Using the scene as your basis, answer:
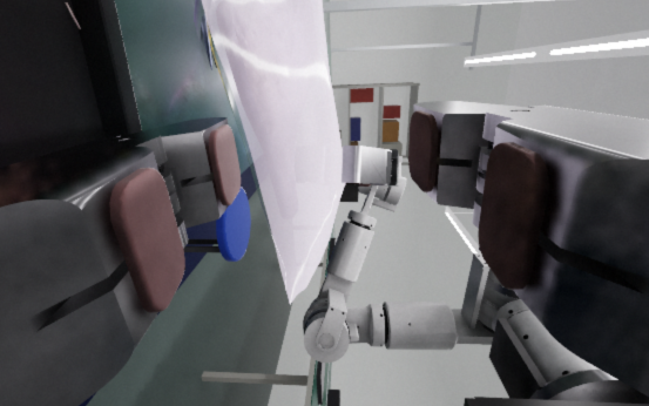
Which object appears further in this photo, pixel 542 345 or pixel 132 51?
pixel 542 345

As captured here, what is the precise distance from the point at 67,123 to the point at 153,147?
12.9 cm

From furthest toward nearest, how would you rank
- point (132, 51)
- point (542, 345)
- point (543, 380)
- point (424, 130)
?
point (542, 345) > point (543, 380) > point (132, 51) > point (424, 130)

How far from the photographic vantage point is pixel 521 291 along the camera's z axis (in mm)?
66

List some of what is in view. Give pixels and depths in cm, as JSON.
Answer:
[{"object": "translucent bag", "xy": [299, 173], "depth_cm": 18.8}, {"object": "blue stool", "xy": [232, 222], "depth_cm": 123.1}]

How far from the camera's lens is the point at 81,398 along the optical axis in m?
0.053

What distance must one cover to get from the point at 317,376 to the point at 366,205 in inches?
50.07

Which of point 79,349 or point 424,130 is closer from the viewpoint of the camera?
point 79,349

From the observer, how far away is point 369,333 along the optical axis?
2.099 feet

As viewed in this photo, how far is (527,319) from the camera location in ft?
1.662

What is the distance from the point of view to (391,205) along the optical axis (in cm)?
70.5

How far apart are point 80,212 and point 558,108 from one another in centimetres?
11.6

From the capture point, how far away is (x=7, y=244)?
4.2 cm

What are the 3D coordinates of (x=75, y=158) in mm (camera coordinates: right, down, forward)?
(-55, -10, 68)

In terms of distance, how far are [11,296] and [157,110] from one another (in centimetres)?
26.6

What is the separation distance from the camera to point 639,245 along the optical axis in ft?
0.146

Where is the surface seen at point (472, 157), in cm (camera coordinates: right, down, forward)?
(5.0, -1.5, 10.6)

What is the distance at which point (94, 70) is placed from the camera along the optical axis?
186 millimetres
